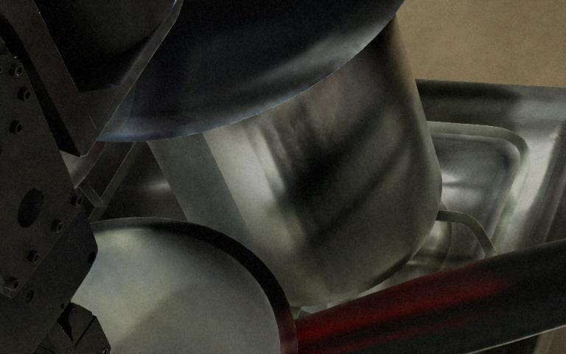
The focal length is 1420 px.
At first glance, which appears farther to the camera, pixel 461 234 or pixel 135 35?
pixel 461 234

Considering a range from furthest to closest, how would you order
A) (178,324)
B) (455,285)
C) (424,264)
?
1. (424,264)
2. (178,324)
3. (455,285)

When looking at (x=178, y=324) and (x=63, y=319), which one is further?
(x=178, y=324)

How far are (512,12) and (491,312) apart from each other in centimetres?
169.2

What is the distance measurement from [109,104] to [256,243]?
0.639 ft

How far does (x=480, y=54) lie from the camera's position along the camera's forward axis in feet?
7.02

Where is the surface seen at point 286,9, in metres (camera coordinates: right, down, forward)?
(0.001, -0.071, 0.603)

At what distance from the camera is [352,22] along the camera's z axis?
0.60 metres

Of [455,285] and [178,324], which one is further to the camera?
[178,324]

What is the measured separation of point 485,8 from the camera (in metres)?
2.21

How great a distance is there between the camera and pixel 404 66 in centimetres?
67.0

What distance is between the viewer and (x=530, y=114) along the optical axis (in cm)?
81.4

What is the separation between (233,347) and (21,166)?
0.23 meters

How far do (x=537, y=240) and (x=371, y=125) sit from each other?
0.488ft

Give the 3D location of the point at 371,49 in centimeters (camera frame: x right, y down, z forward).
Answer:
(4.0, -5.7, 63.1)

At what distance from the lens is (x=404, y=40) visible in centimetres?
221.4

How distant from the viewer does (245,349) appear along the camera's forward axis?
648mm

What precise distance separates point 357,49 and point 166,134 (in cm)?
8.7

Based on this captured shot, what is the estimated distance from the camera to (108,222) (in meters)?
0.62

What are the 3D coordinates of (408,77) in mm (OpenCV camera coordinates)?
(60, -47, 676)

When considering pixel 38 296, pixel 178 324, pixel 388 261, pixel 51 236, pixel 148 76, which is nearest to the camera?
pixel 51 236

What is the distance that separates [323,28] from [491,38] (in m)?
1.60

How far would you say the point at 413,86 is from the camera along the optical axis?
2.243ft
